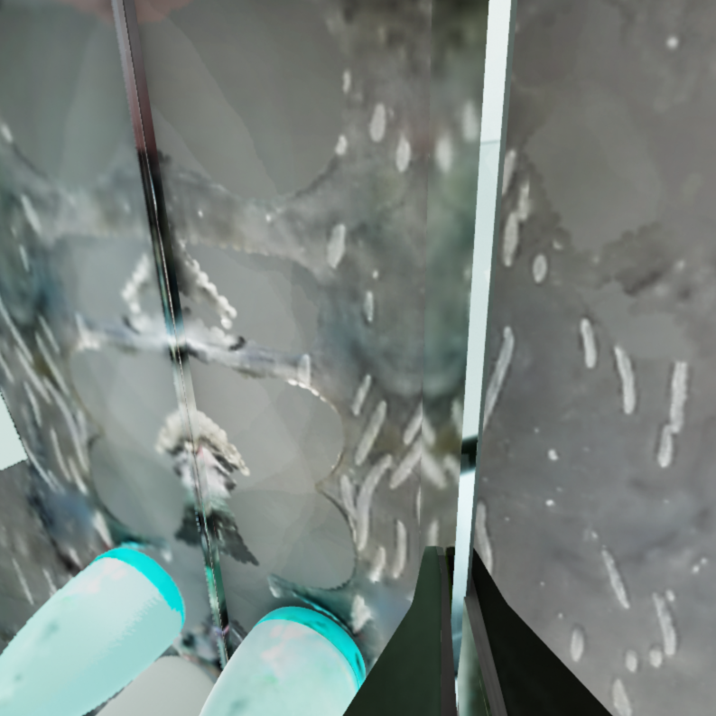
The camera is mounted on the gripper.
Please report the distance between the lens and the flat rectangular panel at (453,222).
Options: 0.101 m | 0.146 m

0.146 m

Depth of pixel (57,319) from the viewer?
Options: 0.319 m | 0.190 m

0.319 m

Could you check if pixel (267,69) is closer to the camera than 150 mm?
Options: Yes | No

No

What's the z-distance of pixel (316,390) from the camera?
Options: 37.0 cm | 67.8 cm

37.0 cm

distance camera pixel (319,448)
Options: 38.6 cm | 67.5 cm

38.6 cm

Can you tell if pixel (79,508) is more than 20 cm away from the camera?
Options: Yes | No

Yes

